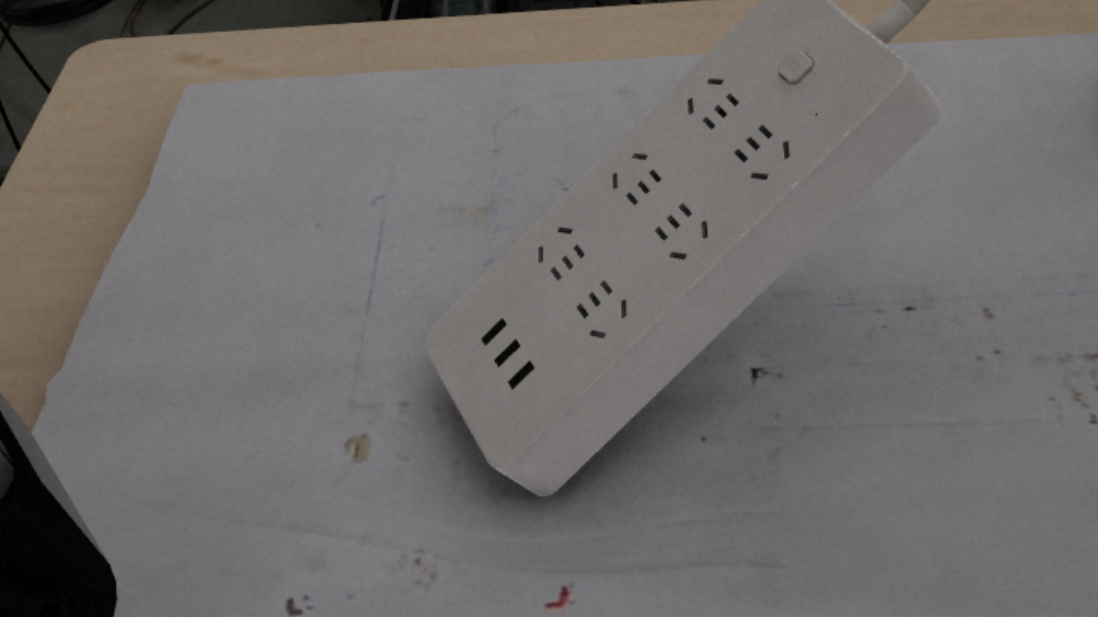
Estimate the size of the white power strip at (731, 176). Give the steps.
Physical size: about 23.2 cm
Opposite edges: (472, 433), (906, 4)
Size in the image = sqrt((906 - 472)^2 + (433 - 4)^2) = 610 px
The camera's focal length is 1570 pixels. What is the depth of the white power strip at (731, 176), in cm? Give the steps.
Depth = focal length * physical size / size in the image = 1570 * 23.2 / 610 = 59.7 cm
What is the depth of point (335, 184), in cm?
78.6
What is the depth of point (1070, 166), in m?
0.737
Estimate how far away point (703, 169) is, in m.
0.596
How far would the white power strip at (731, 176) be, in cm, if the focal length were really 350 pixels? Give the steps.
Depth = focal length * physical size / size in the image = 350 * 23.2 / 610 = 13.3 cm
